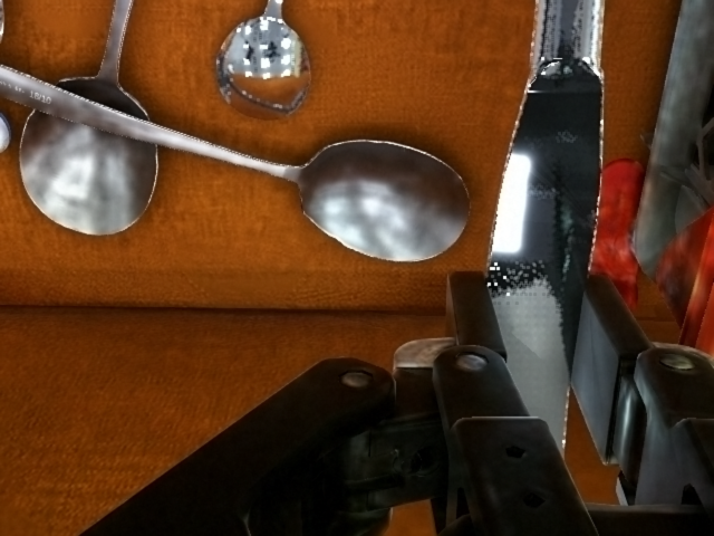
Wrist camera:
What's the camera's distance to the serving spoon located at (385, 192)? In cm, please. ~38.6 centimeters
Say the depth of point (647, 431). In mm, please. ~120 millimeters
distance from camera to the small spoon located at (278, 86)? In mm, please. ~351 millimeters
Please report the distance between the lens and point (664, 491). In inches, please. ~4.4 inches
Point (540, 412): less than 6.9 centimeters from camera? no
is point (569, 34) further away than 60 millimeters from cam yes
